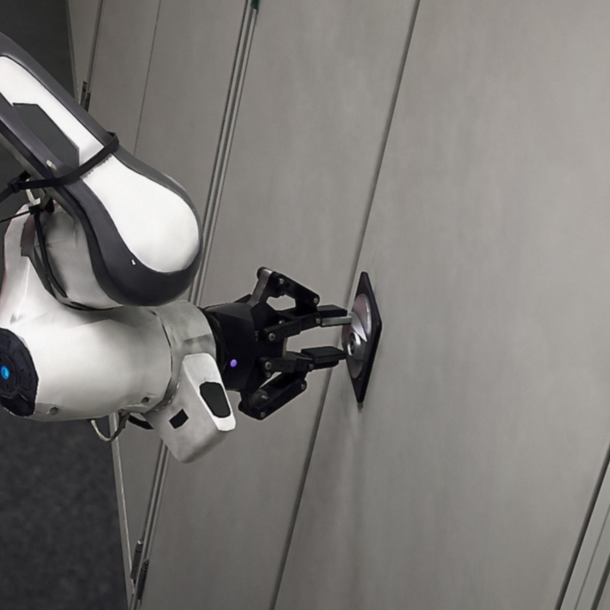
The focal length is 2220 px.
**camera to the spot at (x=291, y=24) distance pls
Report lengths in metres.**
Roughly 2.35m.

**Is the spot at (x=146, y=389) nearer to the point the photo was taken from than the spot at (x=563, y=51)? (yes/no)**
No.

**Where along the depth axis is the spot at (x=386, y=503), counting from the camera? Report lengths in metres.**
Depth: 1.83m.

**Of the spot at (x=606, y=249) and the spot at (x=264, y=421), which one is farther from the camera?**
The spot at (x=264, y=421) is further away.

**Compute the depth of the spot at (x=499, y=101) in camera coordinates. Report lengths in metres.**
Close to 1.61m.

